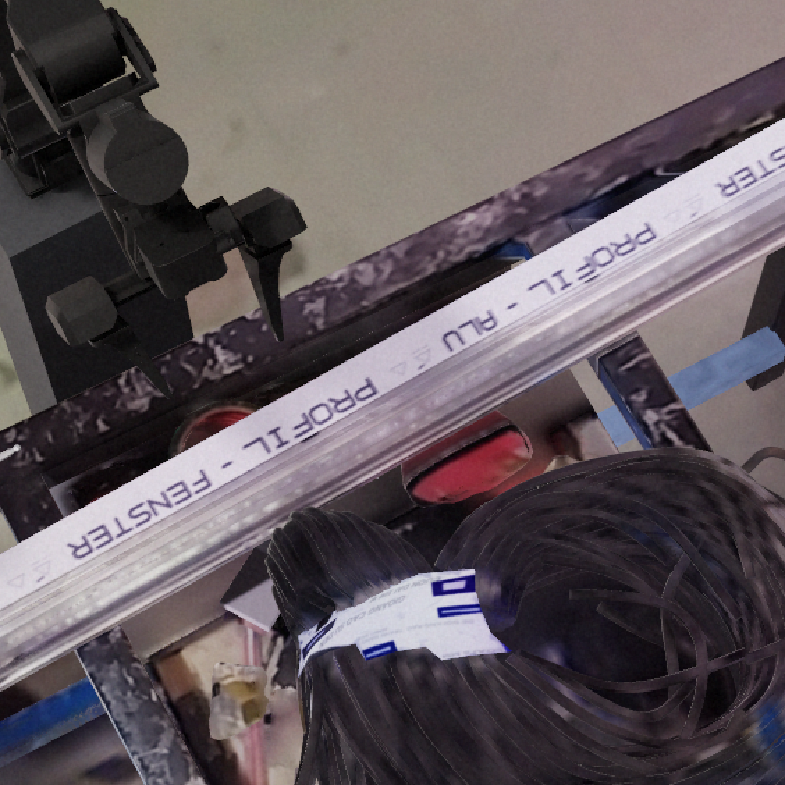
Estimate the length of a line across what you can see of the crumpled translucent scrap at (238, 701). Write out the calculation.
True size ≈ 5.5 cm
Edges: (237, 733), (241, 665)
Apparent size = √((241 − 237)² + (733 − 665)²) = 68 px
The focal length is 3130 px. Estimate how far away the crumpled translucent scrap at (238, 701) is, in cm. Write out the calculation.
Depth = focal length × true size ÷ apparent size = 3130 × 5.5 ÷ 68 = 253.2 cm
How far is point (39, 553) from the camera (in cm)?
239.6
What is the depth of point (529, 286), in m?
2.51
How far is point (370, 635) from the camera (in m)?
2.35
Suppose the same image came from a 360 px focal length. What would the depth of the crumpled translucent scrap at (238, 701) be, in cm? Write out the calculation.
Depth = focal length × true size ÷ apparent size = 360 × 5.5 ÷ 68 = 29.1 cm
